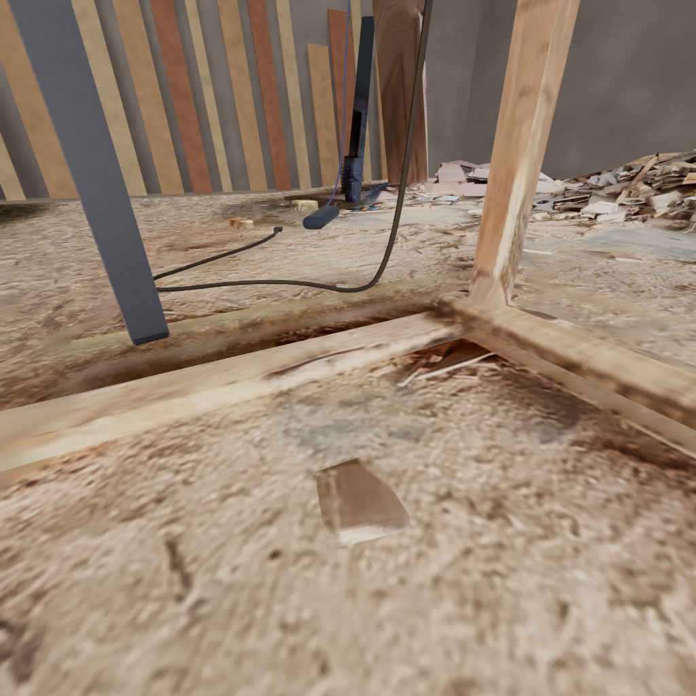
Input: Is it the case that the black power cord at (423, 39) lies farther from the camera than the spot at (535, 92)? Yes or no?
Output: Yes
Input: Depth-wise, the spot at (196, 383) or the brown block at (367, 499): which comes first?
Output: The brown block at (367, 499)
Input: distance from camera to the spot at (43, 404) (m)?
Output: ~0.272 meters
Input: Please identify which of the spot at (612, 341) and the spot at (339, 533) is nearest the camera.
Output: The spot at (339, 533)
Input: I'd like the distance from the camera to the spot at (545, 8). (in m)
Output: ~0.270 meters
Input: distance camera the spot at (507, 234)
(in m)
Output: ~0.347 meters
Input: How far are the black power cord at (423, 39) and the spot at (196, 383) from each other (m)?
Output: ~0.417 meters
